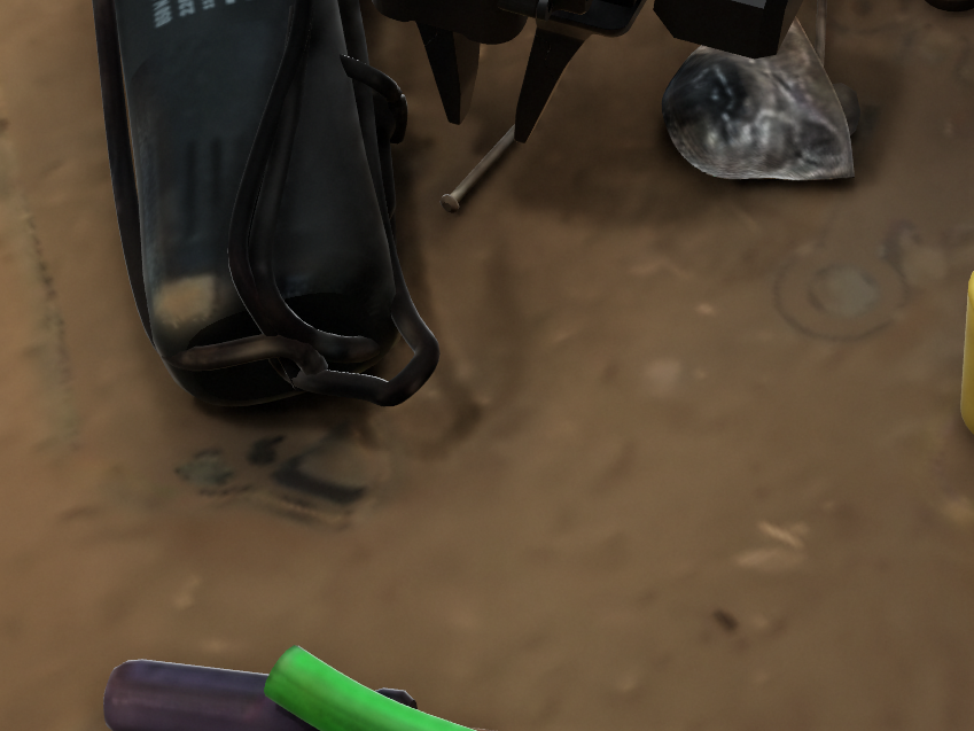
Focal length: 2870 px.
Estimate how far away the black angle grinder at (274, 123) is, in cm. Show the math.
Actual size ≈ 10.1 cm
Endpoints: (107, 145), (407, 106)
Size in pixels = √((407 − 107)² + (145 − 106)²) = 303 px
Depth = focal length × actual size ÷ size in pixels = 2870 × 10.1 ÷ 303 = 95.7 cm
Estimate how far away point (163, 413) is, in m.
0.914
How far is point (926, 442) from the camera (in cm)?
87.4
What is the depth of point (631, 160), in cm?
96.7
